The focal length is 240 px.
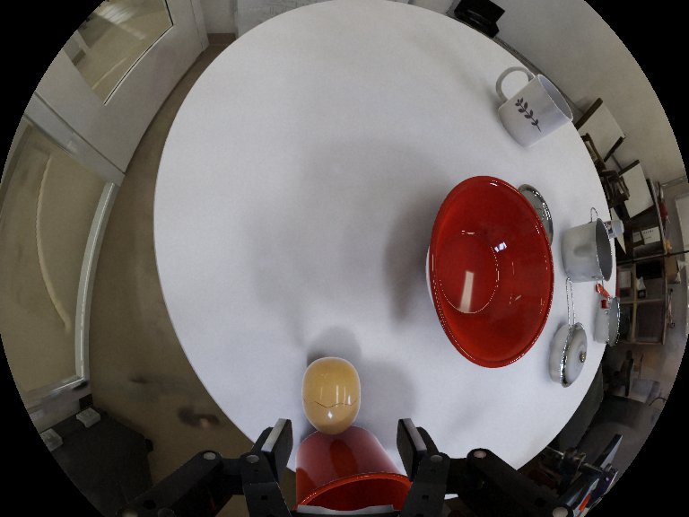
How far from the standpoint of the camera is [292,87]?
0.214m

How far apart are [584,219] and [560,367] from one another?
0.998ft

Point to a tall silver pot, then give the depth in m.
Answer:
(588,259), 0.217 m

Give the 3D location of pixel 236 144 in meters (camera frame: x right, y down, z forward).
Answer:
(-0.101, -0.107, 0.194)

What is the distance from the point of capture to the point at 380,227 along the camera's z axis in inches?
8.27

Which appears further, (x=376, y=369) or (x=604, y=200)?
(x=604, y=200)

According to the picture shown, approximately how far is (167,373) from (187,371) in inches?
4.35

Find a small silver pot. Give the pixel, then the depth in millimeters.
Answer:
(611,325), 277 millimeters

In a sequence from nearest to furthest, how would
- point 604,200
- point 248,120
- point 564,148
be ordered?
point 248,120
point 564,148
point 604,200

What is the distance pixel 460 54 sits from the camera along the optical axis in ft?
0.963

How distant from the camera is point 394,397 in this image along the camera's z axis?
192 millimetres

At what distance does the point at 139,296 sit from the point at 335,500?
1060mm

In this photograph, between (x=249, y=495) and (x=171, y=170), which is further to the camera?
(x=171, y=170)

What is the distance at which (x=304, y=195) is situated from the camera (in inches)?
7.89

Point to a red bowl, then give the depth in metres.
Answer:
(482, 217), 0.215 metres

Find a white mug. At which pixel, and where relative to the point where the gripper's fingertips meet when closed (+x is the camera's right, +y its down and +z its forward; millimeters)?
(539, 116), offset (265, -294, 94)

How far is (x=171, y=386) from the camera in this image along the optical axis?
0.738 metres

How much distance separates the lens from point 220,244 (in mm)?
181

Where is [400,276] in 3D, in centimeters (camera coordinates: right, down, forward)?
(4.9, 1.5, 20.8)

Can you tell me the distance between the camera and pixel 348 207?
207 millimetres

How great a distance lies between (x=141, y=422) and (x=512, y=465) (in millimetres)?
1365
